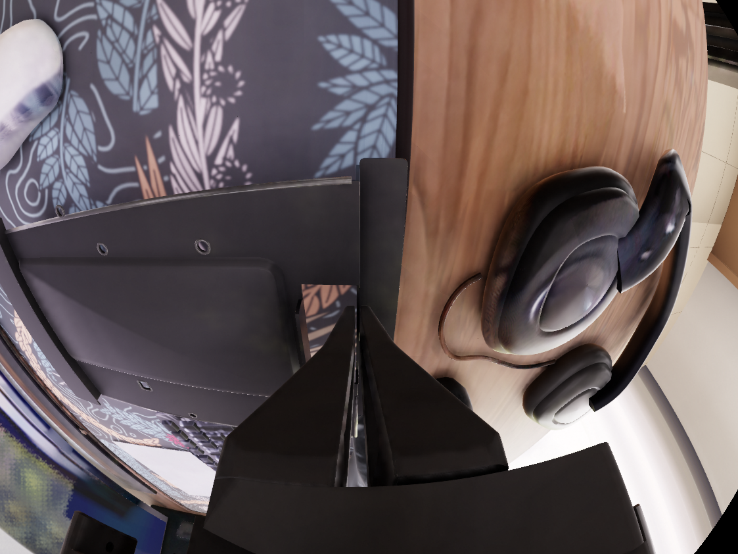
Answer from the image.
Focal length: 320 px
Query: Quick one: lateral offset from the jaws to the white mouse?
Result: Left 15.1 centimeters.
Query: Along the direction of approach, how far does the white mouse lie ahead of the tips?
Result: 2.1 centimeters.
